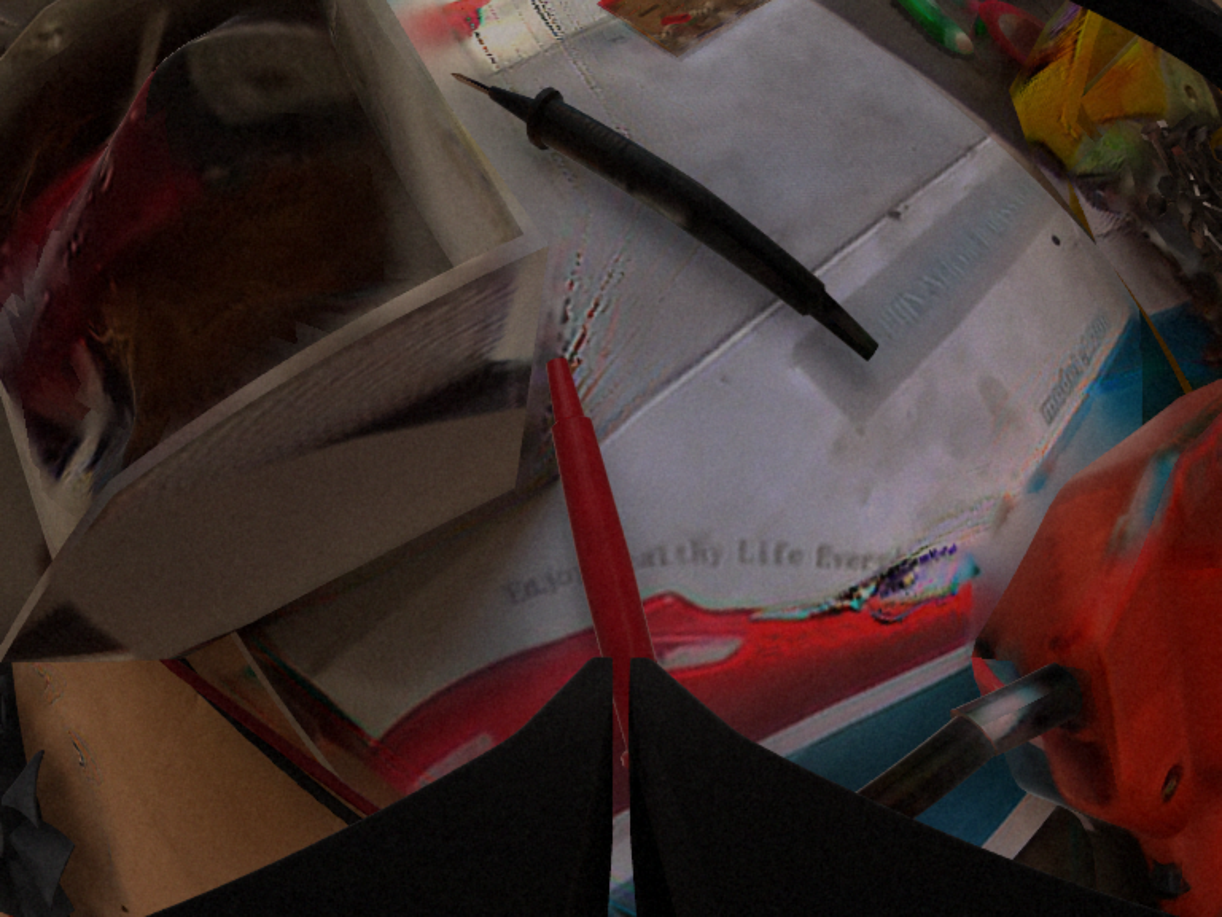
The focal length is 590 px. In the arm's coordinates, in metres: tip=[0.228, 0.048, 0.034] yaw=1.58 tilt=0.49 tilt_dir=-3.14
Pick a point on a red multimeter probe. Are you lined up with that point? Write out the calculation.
Red multimeter probe: pixel (595, 518)
Where the gripper would land: (617, 665)
Offset right in the image ≈ -0.004 m
Offset up in the image ≈ 0.031 m
Image right, in the arm's axes = (cos(yaw), sin(yaw)) = (cos(1.58), sin(1.58)) = (-0.009, 1.000)
Image up, in the arm's axes = (-sin(yaw), cos(yaw)) = (-1.000, -0.009)
Move = offset right × image right + offset up × image up = -0.004 × (-0.009, 1.000) + 0.031 × (-1.000, -0.009) = (-0.031, -0.004) m
Target = tip + move = (0.228, 0.048) + (-0.031, -0.004) = (0.197, 0.044) m
Length of the move = √((-0.031)² + (-0.004)²) = 0.031 m
Lined up (within 0.02 m)? 0.031 ≥ 0.02, so no
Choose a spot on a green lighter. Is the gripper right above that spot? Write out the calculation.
Green lighter: pixel (947, 26)
Where the gripper would land: (617, 665)
Offset right in the image ≈ 0.150 m
Offset up in the image ≈ 0.244 m
Image right, in the arm's axes = (cos(yaw), sin(yaw)) = (cos(1.58), sin(1.58)) = (-0.009, 1.000)
Image up, in the arm's axes = (-sin(yaw), cos(yaw)) = (-1.000, -0.009)
Move = offset right × image right + offset up × image up = 0.150 × (-0.009, 1.000) + 0.244 × (-1.000, -0.009) = (-0.245, 0.148) m
Target = tip + move = (0.228, 0.048) + (-0.245, 0.148) = (-0.017, 0.196) m
Length of the move = √((-0.245)² + 0.148²) = 0.286 m
Lined up (within 0.02 m)? 0.286 ≥ 0.02, so no
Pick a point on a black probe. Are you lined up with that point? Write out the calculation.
Black probe: pixel (575, 124)
Where the gripper would land: (617, 665)
Offset right in the image ≈ -0.010 m
Offset up in the image ≈ 0.135 m
Image right, in the arm's axes = (cos(yaw), sin(yaw)) = (cos(1.58), sin(1.58)) = (-0.009, 1.000)
Image up, in the arm's axes = (-sin(yaw), cos(yaw)) = (-1.000, -0.009)
Move = offset right × image right + offset up × image up = -0.010 × (-0.009, 1.000) + 0.135 × (-1.000, -0.009) = (-0.135, -0.011) m
Target = tip + move = (0.228, 0.048) + (-0.135, -0.011) = (0.093, 0.037) m
Length of the move = √((-0.135)² + (-0.011)²) = 0.135 m
Lined up (within 0.02 m)? 0.135 ≥ 0.02, so no
